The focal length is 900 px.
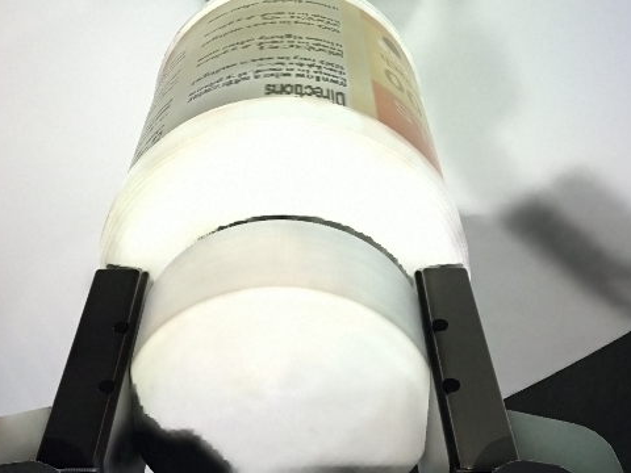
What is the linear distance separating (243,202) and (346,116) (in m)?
0.019

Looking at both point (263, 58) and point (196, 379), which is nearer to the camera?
point (196, 379)

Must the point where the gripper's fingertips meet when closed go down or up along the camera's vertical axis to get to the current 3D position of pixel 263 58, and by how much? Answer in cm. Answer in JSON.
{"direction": "up", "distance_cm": 4.0}

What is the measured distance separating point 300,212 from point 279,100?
0.68 inches

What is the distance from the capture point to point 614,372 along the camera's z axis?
1.633 meters

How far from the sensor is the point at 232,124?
0.120m

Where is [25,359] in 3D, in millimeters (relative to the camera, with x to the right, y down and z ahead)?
(-91, 38, 280)

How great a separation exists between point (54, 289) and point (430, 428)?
18.2cm

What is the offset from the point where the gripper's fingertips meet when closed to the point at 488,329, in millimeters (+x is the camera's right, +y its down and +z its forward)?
(57, 16, 143)

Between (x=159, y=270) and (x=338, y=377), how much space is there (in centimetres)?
3.1

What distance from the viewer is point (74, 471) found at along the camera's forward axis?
0.303 feet

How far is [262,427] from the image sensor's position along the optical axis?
0.368ft

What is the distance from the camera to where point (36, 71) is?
9.01 inches

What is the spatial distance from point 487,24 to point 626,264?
8.6cm

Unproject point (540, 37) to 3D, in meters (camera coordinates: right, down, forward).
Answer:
(0.056, -0.050, 0.224)

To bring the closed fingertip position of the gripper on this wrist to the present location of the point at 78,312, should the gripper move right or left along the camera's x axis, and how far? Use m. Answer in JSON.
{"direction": "left", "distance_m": 0.067}

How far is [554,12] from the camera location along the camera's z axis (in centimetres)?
22.1

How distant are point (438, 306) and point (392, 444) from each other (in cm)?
1.9

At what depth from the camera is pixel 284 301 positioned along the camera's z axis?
0.334 ft

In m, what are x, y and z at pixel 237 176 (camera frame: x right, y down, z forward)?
(-0.010, -0.008, 0.117)

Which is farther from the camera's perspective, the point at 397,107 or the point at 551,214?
the point at 551,214

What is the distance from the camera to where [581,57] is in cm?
22.7

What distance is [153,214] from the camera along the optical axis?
0.121 m

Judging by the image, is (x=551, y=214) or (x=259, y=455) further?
(x=551, y=214)

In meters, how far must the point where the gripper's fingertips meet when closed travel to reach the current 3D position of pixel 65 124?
0.130

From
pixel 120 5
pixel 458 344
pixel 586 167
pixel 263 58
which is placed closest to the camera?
pixel 458 344

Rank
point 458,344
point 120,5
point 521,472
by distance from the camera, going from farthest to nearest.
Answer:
point 120,5
point 458,344
point 521,472
